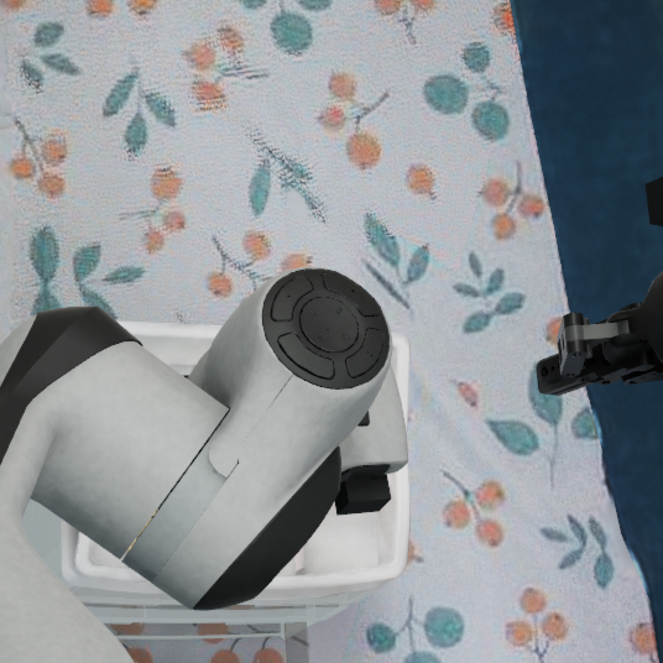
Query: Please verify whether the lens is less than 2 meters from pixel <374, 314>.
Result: yes
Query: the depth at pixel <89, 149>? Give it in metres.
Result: roughly 2.16 meters
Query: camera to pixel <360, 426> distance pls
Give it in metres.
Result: roughly 1.65 meters
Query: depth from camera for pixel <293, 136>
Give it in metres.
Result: roughly 2.22 meters
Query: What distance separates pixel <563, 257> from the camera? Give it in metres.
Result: roughly 2.27 meters
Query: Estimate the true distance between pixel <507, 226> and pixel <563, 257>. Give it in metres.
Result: roughly 0.05 meters
